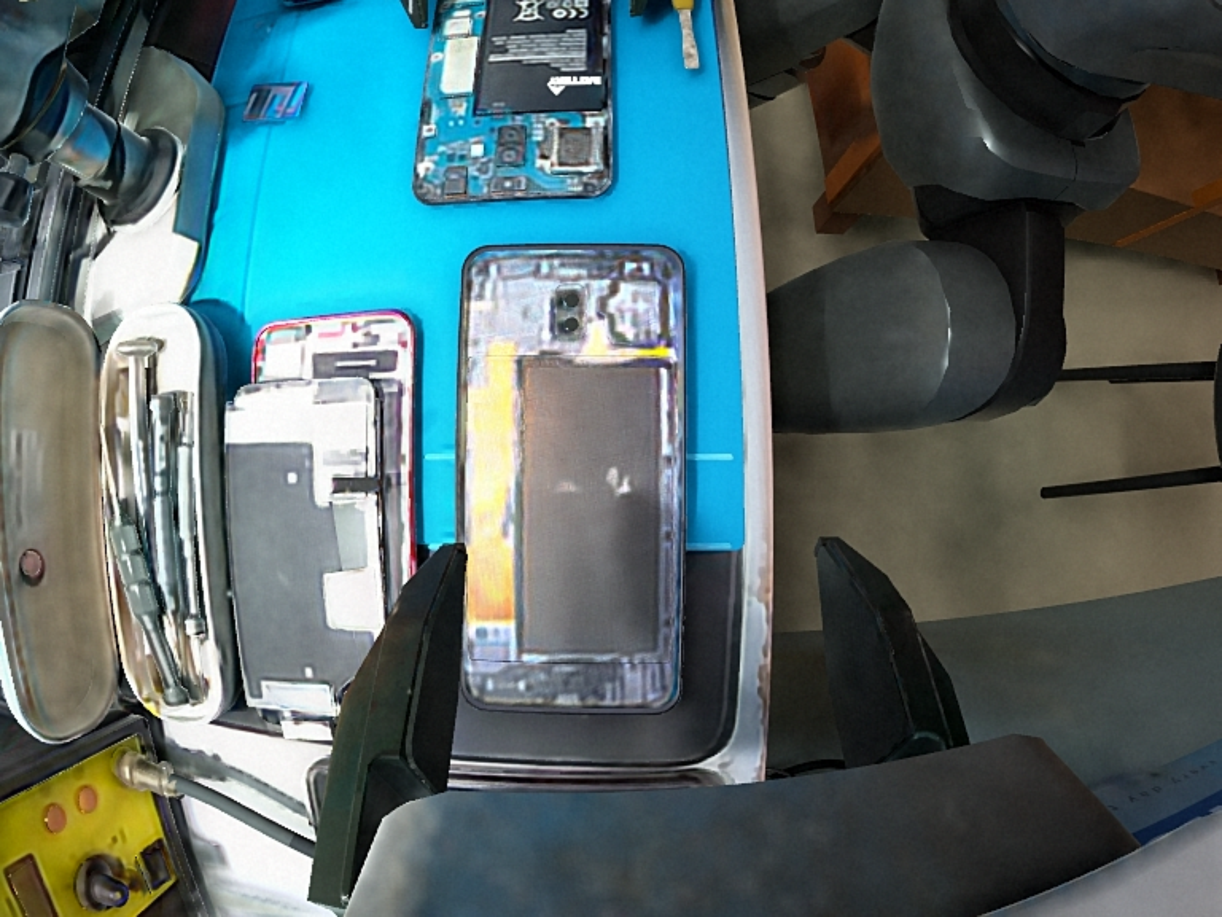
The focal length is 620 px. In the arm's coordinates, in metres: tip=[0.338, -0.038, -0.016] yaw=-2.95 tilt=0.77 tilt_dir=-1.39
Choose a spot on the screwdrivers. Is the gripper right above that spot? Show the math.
Screwdrivers: at (186, 486)
Spot straight below the gripper: (633, 518)
Gap right in the picture ~ -0.163 m
Gap up in the picture ~ 0.009 m
Picture right, in the arm's axes = (cos(yaw), sin(yaw)) = (cos(-2.95), sin(-2.95)) = (-0.982, -0.190)
Picture up, in the arm's axes = (-sin(yaw), cos(yaw)) = (0.190, -0.982)
Move = gap right * picture right + gap up * picture up = -0.163 * (-0.982, -0.190) + 0.009 * (0.190, -0.982) = (0.162, 0.022) m
Goal = tip + move = (0.338, -0.038) + (0.162, 0.022) = (0.500, -0.016) m
Distance to move = sqrt(0.162**2 + 0.022**2) = 0.163 m
Lined up (within 0.02 m)? 0.163 >= 0.02, so no
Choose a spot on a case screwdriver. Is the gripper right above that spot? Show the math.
Case screwdriver: at (169, 604)
Spot straight below the gripper: (633, 518)
Gap right in the picture ~ -0.176 m
Gap up in the picture ~ -0.036 m
Picture right, in the arm's axes = (cos(yaw), sin(yaw)) = (cos(-2.95), sin(-2.95)) = (-0.982, -0.190)
Picture up, in the arm's axes = (-sin(yaw), cos(yaw)) = (0.190, -0.982)
Move = gap right * picture right + gap up * picture up = -0.176 * (-0.982, -0.190) + (-0.036) * (0.190, -0.982) = (0.166, 0.069) m
Goal = tip + move = (0.338, -0.038) + (0.166, 0.069) = (0.504, 0.031) m
Distance to move = sqrt(0.166**2 + 0.069**2) = 0.180 m
Lined up (within 0.02 m)? 0.180 >= 0.02, so no
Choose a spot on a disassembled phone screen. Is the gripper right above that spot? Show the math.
Disassembled phone screen: at (299, 507)
Spot straight below the gripper: (633, 518)
Gap right in the picture ~ -0.116 m
Gap up in the picture ~ 0.003 m
Picture right, in the arm's axes = (cos(yaw), sin(yaw)) = (cos(-2.95), sin(-2.95)) = (-0.982, -0.190)
Picture up, in the arm's axes = (-sin(yaw), cos(yaw)) = (0.190, -0.982)
Move = gap right * picture right + gap up * picture up = -0.116 * (-0.982, -0.190) + 0.003 * (0.190, -0.982) = (0.114, 0.019) m
Goal = tip + move = (0.338, -0.038) + (0.114, 0.019) = (0.452, -0.019) m
Distance to move = sqrt(0.114**2 + 0.019**2) = 0.116 m
Lined up (within 0.02 m)? 0.116 >= 0.02, so no
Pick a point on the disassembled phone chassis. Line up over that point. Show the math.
Disassembled phone chassis: at (551, 67)
Spot straight below the gripper: (633, 518)
Gap right in the picture ~ -0.030 m
Gap up in the picture ~ 0.170 m
Picture right, in the arm's axes = (cos(yaw), sin(yaw)) = (cos(-2.95), sin(-2.95)) = (-0.982, -0.190)
Picture up, in the arm's axes = (-sin(yaw), cos(yaw)) = (0.190, -0.982)
Move = gap right * picture right + gap up * picture up = -0.030 * (-0.982, -0.190) + 0.170 * (0.190, -0.982) = (0.062, -0.161) m
Goal = tip + move = (0.338, -0.038) + (0.062, -0.161) = (0.400, -0.199) m
Distance to move = sqrt(0.062**2 + (-0.161)**2) = 0.173 m
Lined up already (within 0.02 m)? 0.173 >= 0.02, so no
